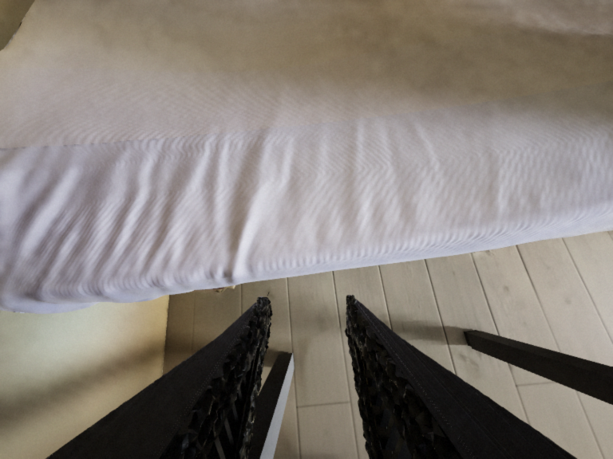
**Question:** Find which of point (599, 70) and point (25, 280) lies farther from the camera. Tell me briefly.
**Answer:** Between point (599, 70) and point (25, 280), the greater distance from the camera belongs to point (599, 70).

**Question:** Point (412, 104) is less than 0.5m from camera, true? (Y/N)
**Answer:** Y.

**Question:** Point (359, 145) closer than 0.1m to the lens? (Y/N)
**Answer:** N.

**Question:** Distance of point (241, 218) from the lens? In m, please. Tell me briefly.
**Answer:** Point (241, 218) sits 0.180m from the camera.

**Question:** Determine whether point (96, 372) or point (431, 324) is closer to the camera. Tell me briefly.
**Answer:** Comparing how far point (96, 372) and point (431, 324) are from the camera, the nearer is point (96, 372).

**Question:** Measure point (241, 218) to point (599, 70), straight line. In m, please. Tell me briefly.
**Answer:** Measured in 3D, the distance from point (241, 218) to point (599, 70) is 0.449m.

